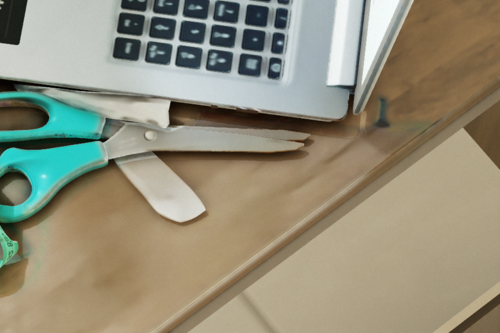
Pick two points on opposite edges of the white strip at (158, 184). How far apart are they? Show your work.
Physical span ~ 2.3 cm
Endpoints: (145, 198), (173, 171)
Apparent span = sqrt((173 - 145)**2 + (198 - 171)**2) = 39 px
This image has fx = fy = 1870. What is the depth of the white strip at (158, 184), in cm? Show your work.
Distance = focal length * physical span / apparent span = 1870 * 2.3 / 39 = 110.3 cm
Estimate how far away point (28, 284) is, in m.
1.06
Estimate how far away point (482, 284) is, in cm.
185.1
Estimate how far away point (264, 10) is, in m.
1.11
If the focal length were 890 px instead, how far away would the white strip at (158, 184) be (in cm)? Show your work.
Distance = focal length * physical span / apparent span = 890 * 2.3 / 39 = 52.5 cm
